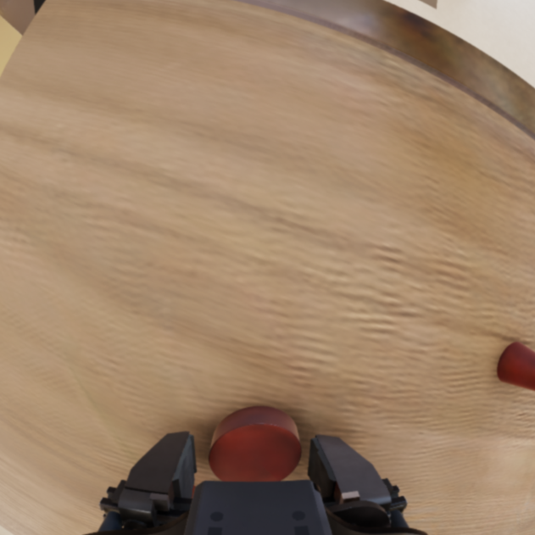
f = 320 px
Estimate how far the spot at pixel <431, 165> sits to the left or right of the gripper tips. Reply in plain English.
=> 8.5 cm right to line up with the spot at pixel <431, 165>.
Before grasping the spot at pixel <431, 110>, what lateral and vertical alignment move is needed? Reply in plain English.
=> That's 9.0 cm right and 15.8 cm up.
How far is the spot at pixel <431, 110> from me, looking through this camera? Reply in plain English.
=> Approximately 13.4 cm.
